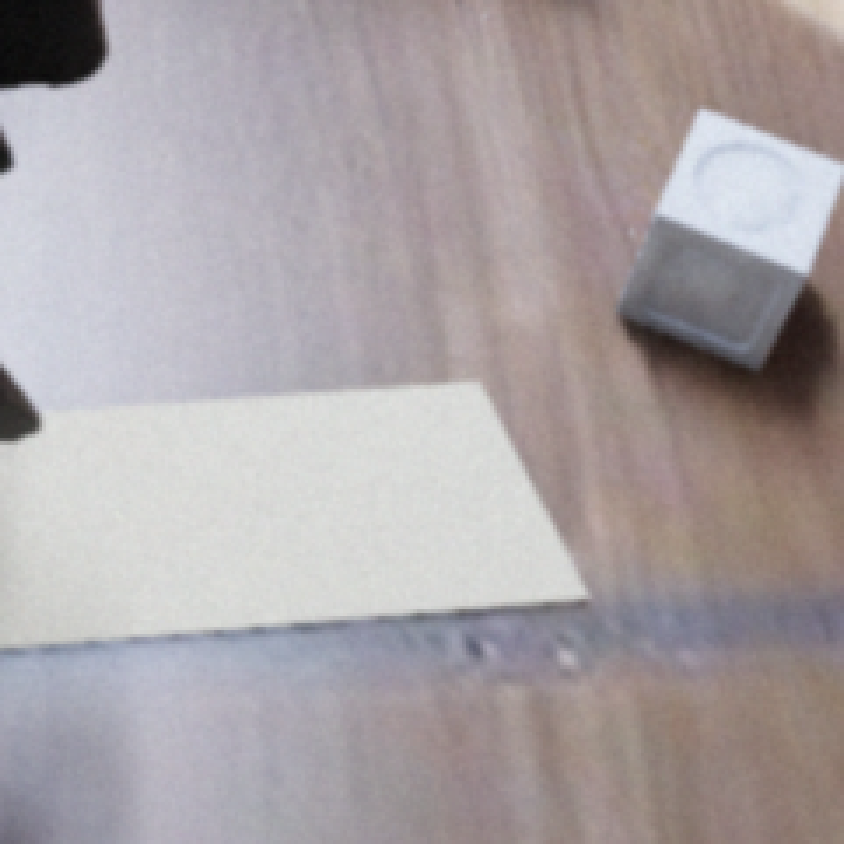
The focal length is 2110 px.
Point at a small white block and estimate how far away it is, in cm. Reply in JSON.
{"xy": [695, 274], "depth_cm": 69.1}
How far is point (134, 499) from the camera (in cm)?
64.7
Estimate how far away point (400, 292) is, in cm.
70.9
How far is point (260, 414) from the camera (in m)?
0.672
